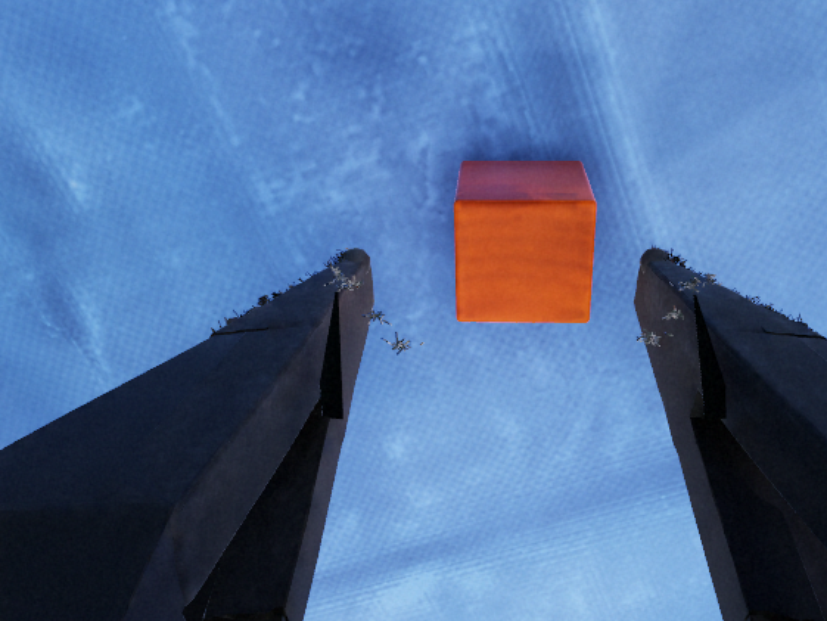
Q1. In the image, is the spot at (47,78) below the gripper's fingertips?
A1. no

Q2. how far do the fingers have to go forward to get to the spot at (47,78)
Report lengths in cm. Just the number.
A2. 3.8

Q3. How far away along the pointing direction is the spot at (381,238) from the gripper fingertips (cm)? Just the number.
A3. 2.7

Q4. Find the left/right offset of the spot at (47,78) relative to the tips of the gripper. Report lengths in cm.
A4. left: 9.2

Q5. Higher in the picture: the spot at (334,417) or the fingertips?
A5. the fingertips

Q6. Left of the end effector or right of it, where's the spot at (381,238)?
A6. left

